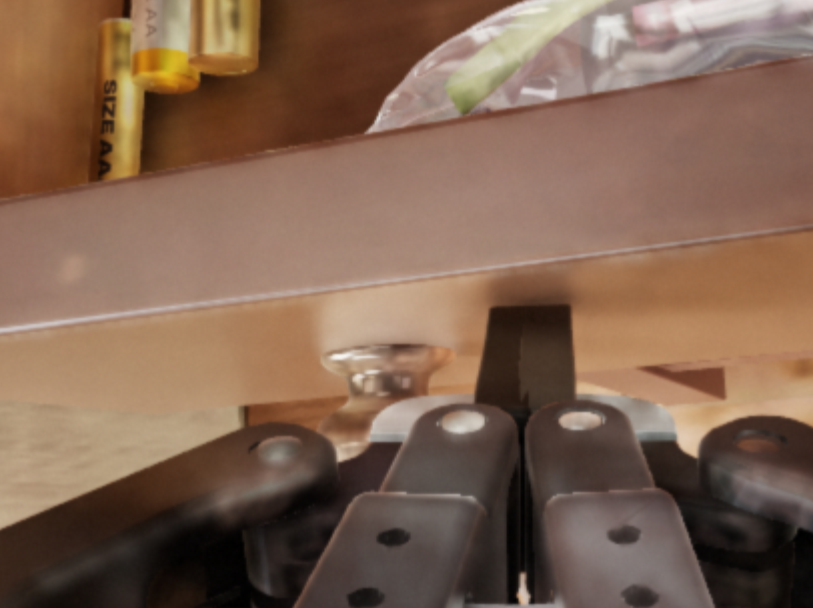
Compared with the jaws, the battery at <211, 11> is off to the left.
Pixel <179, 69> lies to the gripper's left.
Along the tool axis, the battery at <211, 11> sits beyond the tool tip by 0.090m.
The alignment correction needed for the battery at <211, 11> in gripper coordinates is 0.067m to the left and 0.040m up.
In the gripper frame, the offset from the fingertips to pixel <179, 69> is 0.075m to the left, 0.028m up and 0.092m forward.
